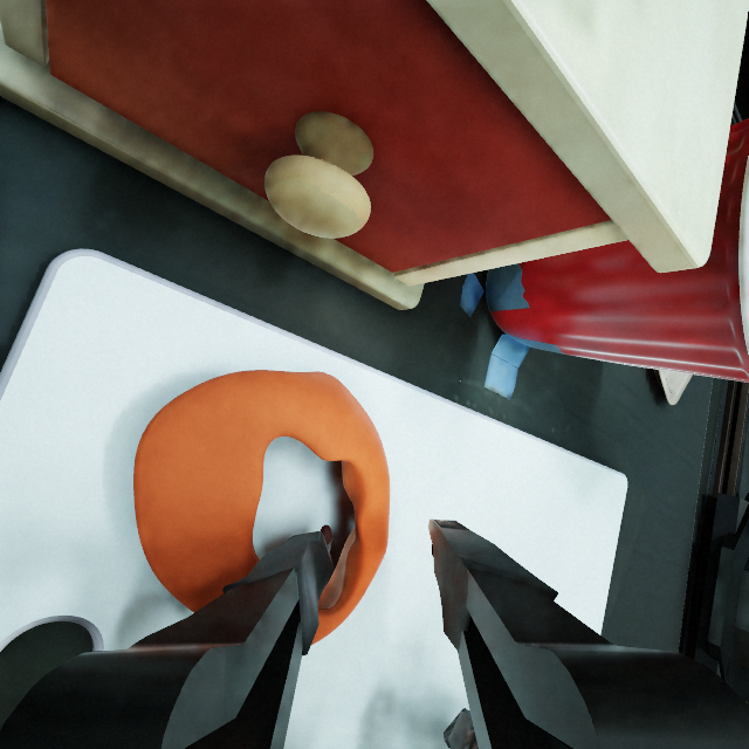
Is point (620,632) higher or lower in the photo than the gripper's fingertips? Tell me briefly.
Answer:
In the photo, point (620,632) appears lower than the gripper's fingertips.
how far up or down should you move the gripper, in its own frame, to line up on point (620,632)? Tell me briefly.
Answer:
You'd move 0.184 meters down.
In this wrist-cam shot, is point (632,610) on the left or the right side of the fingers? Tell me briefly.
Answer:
I'm going with right.
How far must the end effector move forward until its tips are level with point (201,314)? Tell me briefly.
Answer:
I'd say 0.016 meters.
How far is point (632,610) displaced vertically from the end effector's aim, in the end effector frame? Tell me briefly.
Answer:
You need 0.175 meters down.
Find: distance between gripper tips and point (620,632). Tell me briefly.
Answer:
About 0.320 meters from point (620,632).
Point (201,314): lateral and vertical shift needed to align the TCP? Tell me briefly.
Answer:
0.056 meters left and 0.066 meters up, roughly.
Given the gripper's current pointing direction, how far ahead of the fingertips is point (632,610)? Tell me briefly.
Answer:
0.192 meters from the fingertips.
